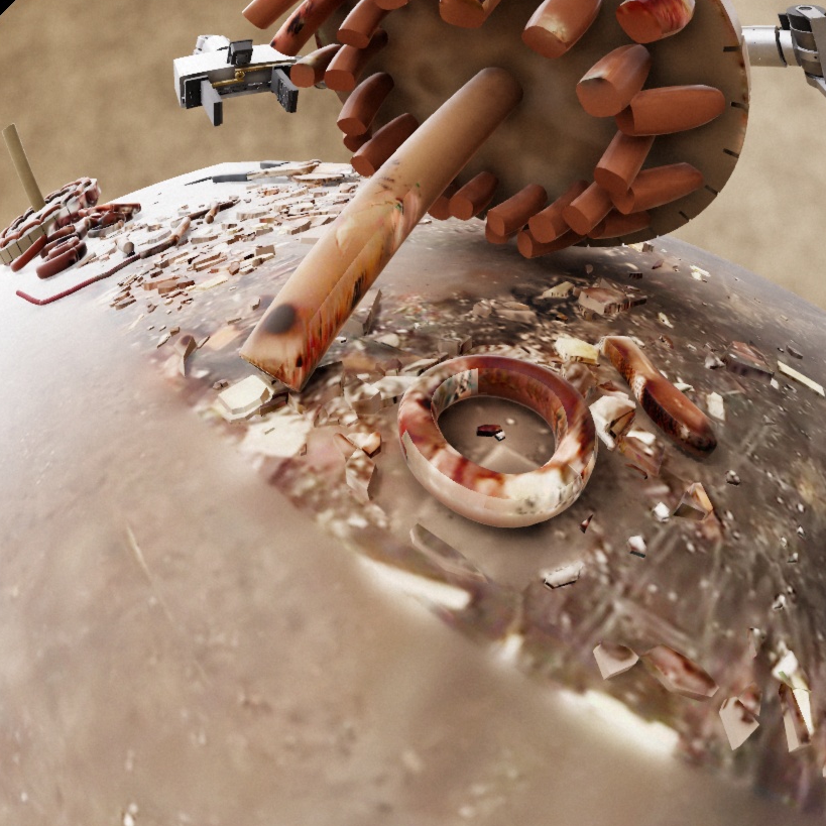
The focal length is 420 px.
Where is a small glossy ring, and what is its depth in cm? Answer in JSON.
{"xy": [526, 378], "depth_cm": 8.4}
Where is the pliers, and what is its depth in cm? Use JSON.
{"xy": [292, 170], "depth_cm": 29.6}
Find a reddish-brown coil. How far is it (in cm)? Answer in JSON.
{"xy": [76, 251], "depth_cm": 19.6}
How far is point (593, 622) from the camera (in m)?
0.058
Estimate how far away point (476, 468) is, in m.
0.068
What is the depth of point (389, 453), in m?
0.083
